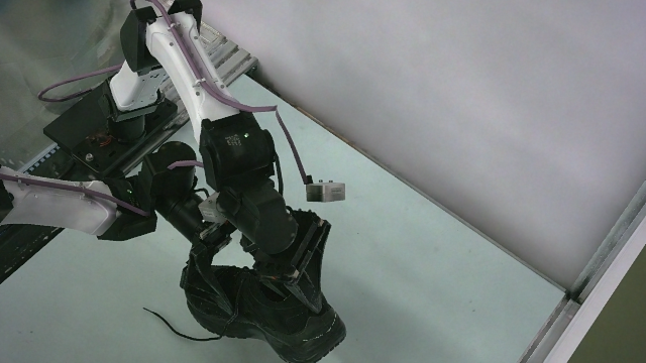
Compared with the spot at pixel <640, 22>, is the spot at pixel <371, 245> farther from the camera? Yes
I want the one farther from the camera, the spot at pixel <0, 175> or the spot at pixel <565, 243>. spot at pixel <565, 243>
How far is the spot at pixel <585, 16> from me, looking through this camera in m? 1.42
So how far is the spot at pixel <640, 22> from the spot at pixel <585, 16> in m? 0.08
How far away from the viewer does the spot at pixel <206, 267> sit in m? 1.41
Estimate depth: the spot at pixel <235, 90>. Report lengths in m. 1.90
